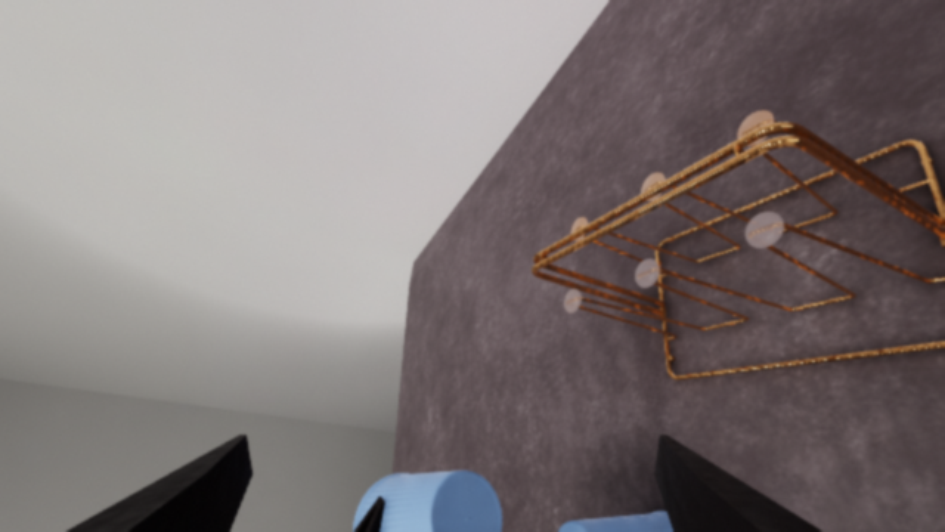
Vertically, in the gripper's view, how far is the gold wire cup rack located at x=756, y=232 from the jaws' center line? Up by 1.5 centimetres.
How far is it from the fingertips to the spot at pixel x=663, y=389? 40.9 centimetres.
After a 8 centimetres push forward along its pointing axis, is the end effector still shy of the gold wire cup rack located at x=756, y=232? Return a boolean. True
Under 20 centimetres from my fingertips to the spot at pixel x=572, y=526? Return a boolean. False
Is the fingertip distance to the spot at pixel x=938, y=206 shorter than 70 centimetres? Return a boolean. True
Exercise: find the lateral displacement from the fingertips to the gold wire cup rack located at x=756, y=232. Right by 16.0 centimetres.
